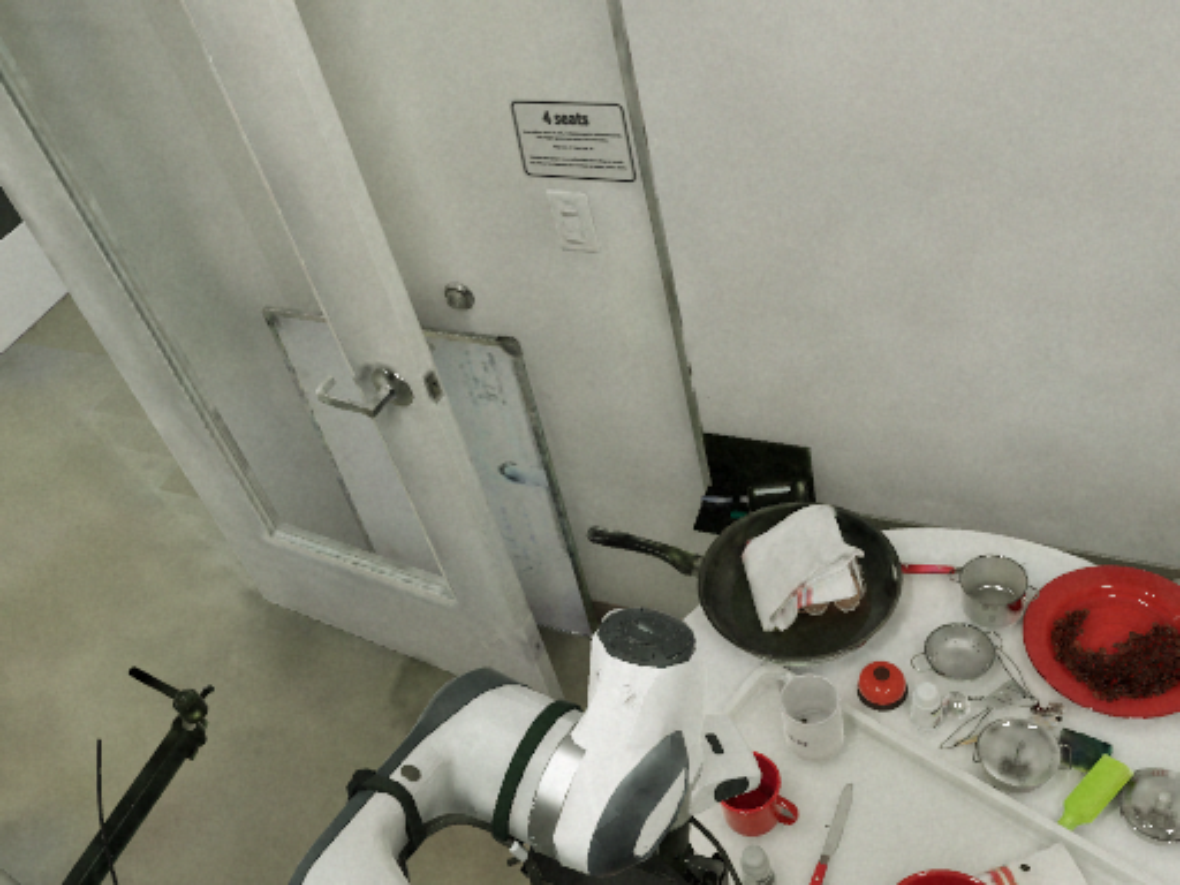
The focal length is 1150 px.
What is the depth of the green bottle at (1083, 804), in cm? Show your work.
True span ≈ 10.9 cm
Opposite edges: (1064, 827), (1119, 763)
Span in the image = √((1119 - 1064)² + (827 - 763)²) = 84 px
Distance from the camera = focal length · true span / span in the image = 1150 · 10.9 / 84 = 149.2 cm
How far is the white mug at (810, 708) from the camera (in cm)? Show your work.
True span ≈ 12.3 cm
Opposite edges: (806, 673), (817, 762)
Span in the image = √((817 - 806)² + (762 - 673)²) = 90 px
Distance from the camera = focal length · true span / span in the image = 1150 · 12.3 / 90 = 157.2 cm
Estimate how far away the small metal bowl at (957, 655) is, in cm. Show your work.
True span ≈ 9.7 cm
Opposite edges: (924, 640), (992, 663)
Span in the image = √((992 - 924)² + (663 - 640)²) = 72 px
Distance from the camera = focal length · true span / span in the image = 1150 · 9.7 / 72 = 154.9 cm
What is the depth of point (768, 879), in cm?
145.8
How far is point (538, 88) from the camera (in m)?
1.721
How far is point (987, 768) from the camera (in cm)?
149.7
